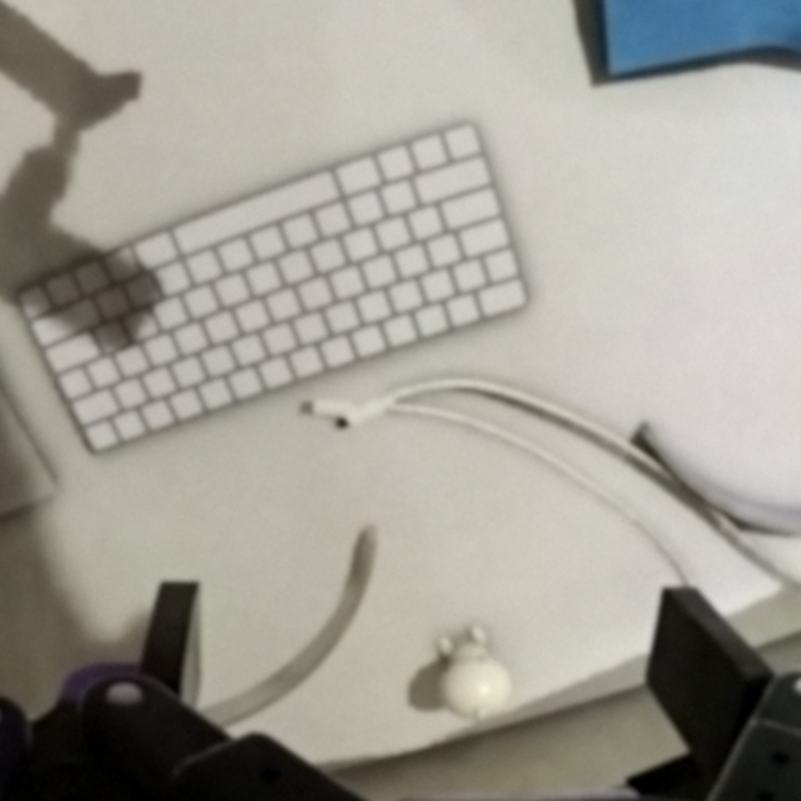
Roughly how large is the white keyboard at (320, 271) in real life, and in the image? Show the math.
Actual size ≈ 27.9 cm
Opposite edges: (47, 365), (504, 209)
Size in pixels = √((504 - 47)² + (365 - 209)²) = 483 px
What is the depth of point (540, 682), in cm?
66.3
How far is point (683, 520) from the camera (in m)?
0.579
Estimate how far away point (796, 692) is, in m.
0.114
